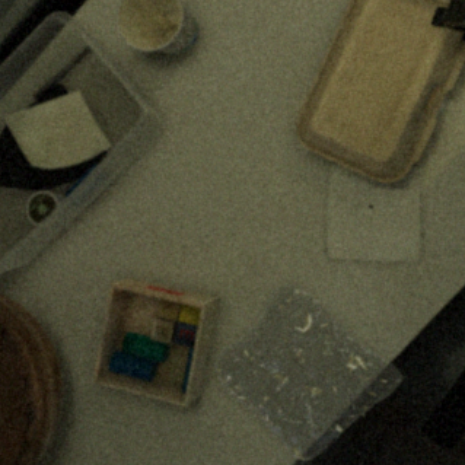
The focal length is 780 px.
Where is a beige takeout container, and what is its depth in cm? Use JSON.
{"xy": [394, 112], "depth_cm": 95.2}
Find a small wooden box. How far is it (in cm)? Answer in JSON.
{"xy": [121, 315], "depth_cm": 106.2}
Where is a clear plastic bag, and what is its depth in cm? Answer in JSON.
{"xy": [293, 392], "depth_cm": 100.0}
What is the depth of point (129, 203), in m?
1.09
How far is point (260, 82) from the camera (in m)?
1.06
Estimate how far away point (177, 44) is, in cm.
101.0
